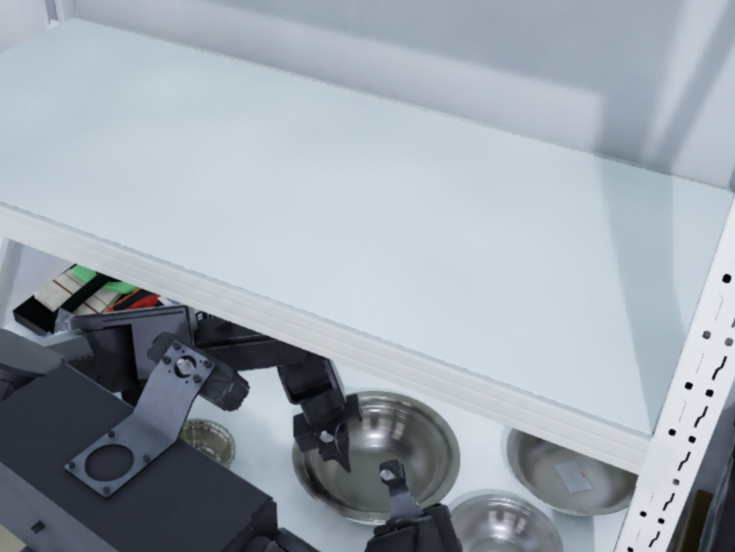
closer one? point 511,517 / point 84,217
(A) point 511,517
(B) point 84,217
(B)
Compute the depth of the steel bowl located at 437,496 in camera coordinates.
(A) 2.1 m
(B) 3.3 m
(C) 5.2 m
(D) 1.3 m
(D)
Tell me the distance between point 340,37 and point 595,81.
(A) 0.1 m
(B) 0.2 m
(C) 0.4 m
(C)
Taking 0.58 m as the threshold, is point 134,237 beyond it from the camera?
(A) No
(B) Yes
(B)
